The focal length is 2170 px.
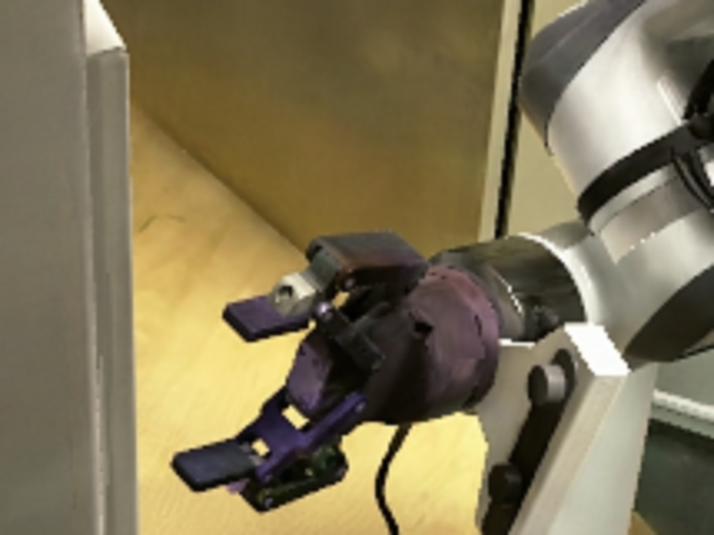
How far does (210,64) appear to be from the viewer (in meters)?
1.688

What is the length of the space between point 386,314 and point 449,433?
0.505 metres

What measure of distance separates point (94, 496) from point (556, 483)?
0.827ft

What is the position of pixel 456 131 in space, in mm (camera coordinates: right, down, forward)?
(66, -90, 1450)

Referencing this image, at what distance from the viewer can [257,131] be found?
1666 millimetres

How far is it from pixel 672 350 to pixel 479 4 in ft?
1.147

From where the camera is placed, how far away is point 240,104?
167.2 cm

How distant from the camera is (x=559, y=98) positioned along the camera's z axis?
43.55 inches

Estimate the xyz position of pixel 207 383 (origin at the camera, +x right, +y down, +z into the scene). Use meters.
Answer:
(-0.107, 0.084, 1.557)

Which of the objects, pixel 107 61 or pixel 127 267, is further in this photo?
pixel 127 267

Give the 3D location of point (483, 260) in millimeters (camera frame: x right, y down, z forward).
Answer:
(63, -3, 1096)

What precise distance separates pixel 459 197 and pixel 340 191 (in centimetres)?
14.8

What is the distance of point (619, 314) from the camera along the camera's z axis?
1.114 metres

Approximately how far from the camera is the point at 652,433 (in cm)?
284.4

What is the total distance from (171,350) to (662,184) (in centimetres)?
58.8

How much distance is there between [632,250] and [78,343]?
34.1cm

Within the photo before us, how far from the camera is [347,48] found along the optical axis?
4.993 ft

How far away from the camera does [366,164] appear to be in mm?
1556

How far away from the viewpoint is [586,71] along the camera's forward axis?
109.6cm
